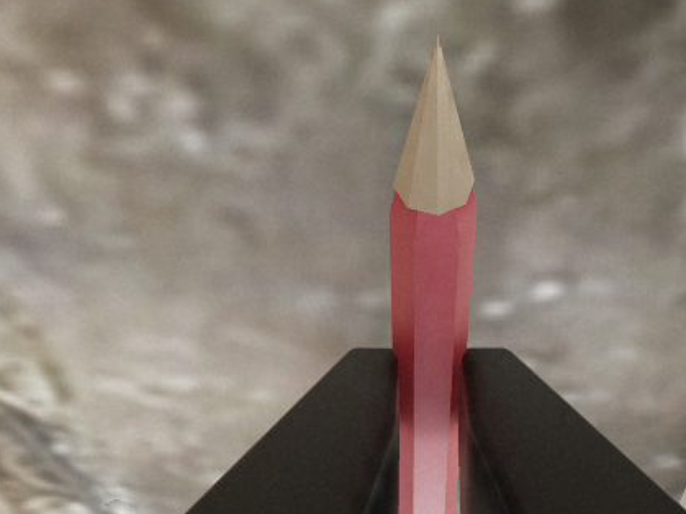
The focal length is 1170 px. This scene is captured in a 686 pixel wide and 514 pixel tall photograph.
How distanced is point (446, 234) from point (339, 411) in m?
0.015

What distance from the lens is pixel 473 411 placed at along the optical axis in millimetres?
82

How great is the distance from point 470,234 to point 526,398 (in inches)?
0.50

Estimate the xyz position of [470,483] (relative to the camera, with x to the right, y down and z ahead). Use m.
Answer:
(0.009, 0.016, 0.083)

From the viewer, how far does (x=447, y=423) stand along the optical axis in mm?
99

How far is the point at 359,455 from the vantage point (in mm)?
75

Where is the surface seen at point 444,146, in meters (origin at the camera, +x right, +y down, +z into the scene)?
(0.006, -0.007, 0.072)

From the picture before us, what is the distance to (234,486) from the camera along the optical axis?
0.233ft

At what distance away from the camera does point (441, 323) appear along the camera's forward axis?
86mm

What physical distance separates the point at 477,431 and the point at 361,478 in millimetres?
11

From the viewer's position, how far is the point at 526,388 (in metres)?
0.086

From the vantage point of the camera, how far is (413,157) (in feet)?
0.239

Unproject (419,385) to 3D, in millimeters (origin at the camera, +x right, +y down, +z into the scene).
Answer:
(6, 10, 93)

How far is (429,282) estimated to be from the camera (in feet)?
0.268

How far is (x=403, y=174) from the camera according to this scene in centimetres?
7.5
